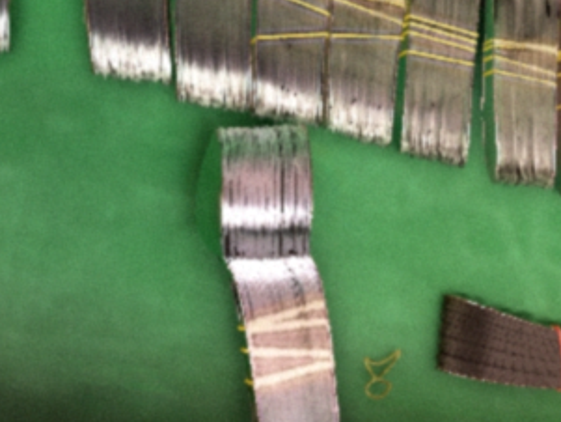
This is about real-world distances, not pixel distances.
| distance between the spot at <200, 312> and the spot at <438, 122> | 0.157 metres. |
| estimated depth of the spot at <274, 419> | 0.422 metres. |
| spatial distance the spot at <274, 419> to the spot at <554, 170> | 0.201 metres. |
| direct distance the spot at <440, 230>–the spot at <56, 316> | 0.200 metres. |
| the spot at <56, 316> distance from viewpoint | 0.416 metres. |
| the spot at <200, 312> distance from lens | 0.434 metres. |
| sensor-to-spot at <315, 219> distance | 0.454 metres. |
